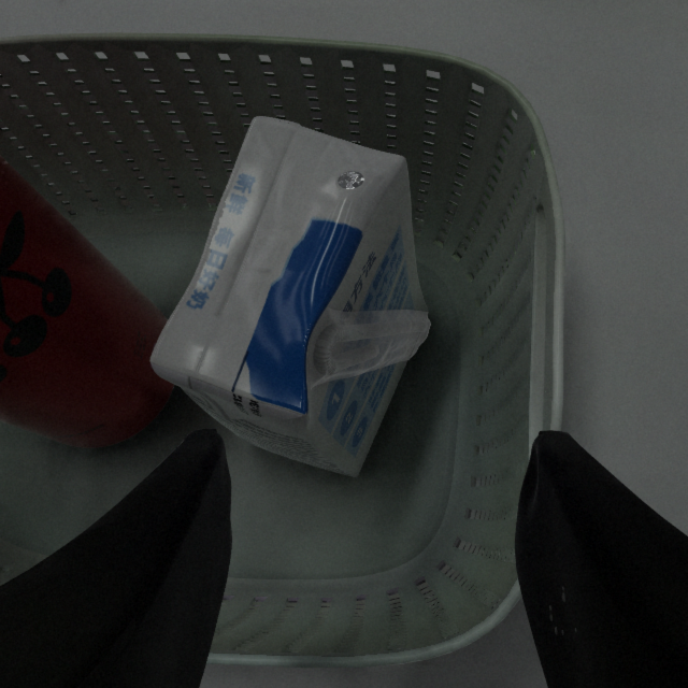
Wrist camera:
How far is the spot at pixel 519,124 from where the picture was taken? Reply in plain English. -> It's 199 millimeters away.
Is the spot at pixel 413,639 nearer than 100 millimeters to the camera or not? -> No.
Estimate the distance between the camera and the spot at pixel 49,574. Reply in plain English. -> Maybe 79 millimeters.
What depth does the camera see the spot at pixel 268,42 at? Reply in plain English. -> Around 206 millimeters.
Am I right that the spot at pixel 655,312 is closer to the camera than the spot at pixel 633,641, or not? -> No.
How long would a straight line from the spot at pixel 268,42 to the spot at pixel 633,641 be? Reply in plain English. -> Somewhere around 175 millimeters.
